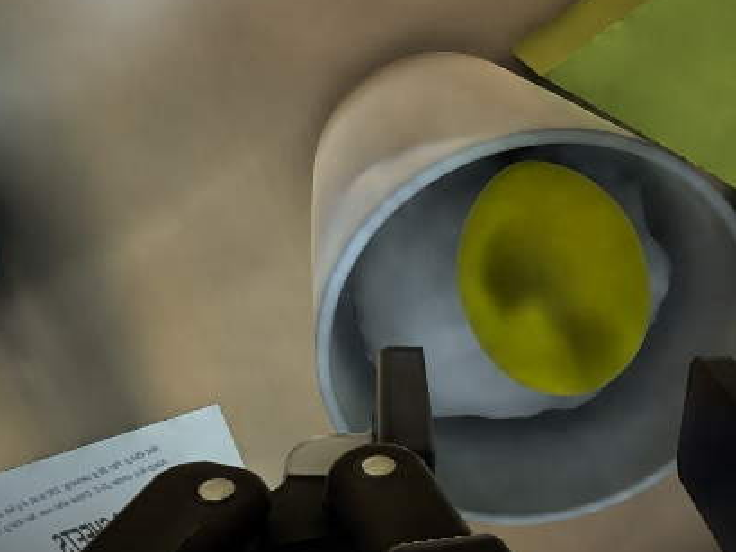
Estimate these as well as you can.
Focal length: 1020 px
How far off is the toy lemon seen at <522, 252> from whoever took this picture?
About 190 mm.

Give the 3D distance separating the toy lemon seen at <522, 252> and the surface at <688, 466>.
About 50 mm.

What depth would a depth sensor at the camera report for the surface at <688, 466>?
About 163 mm.

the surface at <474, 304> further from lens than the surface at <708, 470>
Yes.

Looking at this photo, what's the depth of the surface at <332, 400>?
About 208 mm.

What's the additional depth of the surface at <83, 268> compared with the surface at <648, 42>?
About 44 mm.

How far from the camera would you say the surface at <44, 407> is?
About 333 mm.

